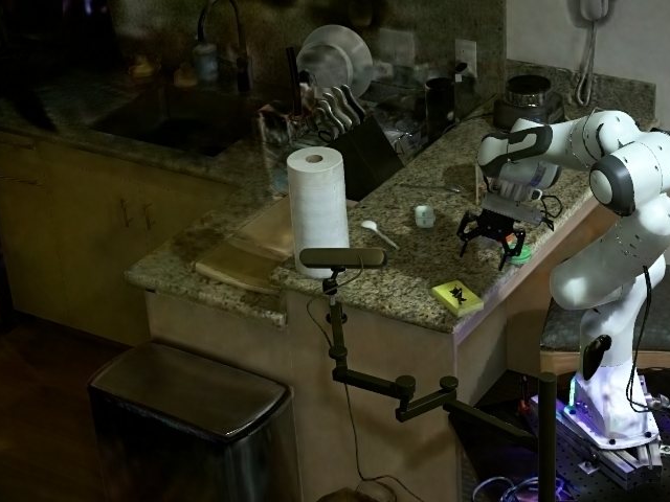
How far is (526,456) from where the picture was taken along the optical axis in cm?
326.6

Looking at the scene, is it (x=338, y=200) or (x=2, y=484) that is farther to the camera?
(x=2, y=484)

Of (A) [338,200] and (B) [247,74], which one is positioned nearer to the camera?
(A) [338,200]

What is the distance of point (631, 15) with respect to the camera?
4.093m

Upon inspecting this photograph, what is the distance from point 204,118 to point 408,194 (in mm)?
1252

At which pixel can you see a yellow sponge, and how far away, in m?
(443,294), 3.400 m

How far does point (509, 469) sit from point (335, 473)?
68.3cm

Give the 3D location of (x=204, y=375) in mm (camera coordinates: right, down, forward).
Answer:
(-328, 314, 3782)

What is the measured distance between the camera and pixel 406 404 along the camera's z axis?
275.5 centimetres

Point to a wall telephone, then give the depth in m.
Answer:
(589, 56), 4.180 m

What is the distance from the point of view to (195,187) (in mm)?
4462

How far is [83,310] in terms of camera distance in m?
5.009

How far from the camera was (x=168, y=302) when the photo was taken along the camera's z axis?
3.847 m

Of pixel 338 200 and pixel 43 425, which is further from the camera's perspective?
pixel 43 425

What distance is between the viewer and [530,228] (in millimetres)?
3684

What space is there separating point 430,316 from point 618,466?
536mm

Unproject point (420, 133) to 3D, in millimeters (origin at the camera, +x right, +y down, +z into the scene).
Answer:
(245, -338, 4323)

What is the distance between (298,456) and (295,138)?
3.502 ft

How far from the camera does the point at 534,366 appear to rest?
4.808m
